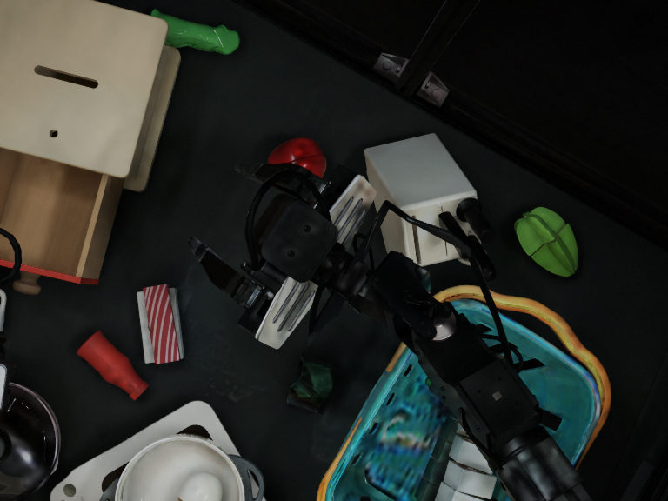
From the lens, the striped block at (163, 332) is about 884mm away.
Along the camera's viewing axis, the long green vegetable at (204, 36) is 906mm out.
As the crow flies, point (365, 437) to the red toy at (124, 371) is 243mm.
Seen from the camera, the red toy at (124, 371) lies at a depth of 886mm.
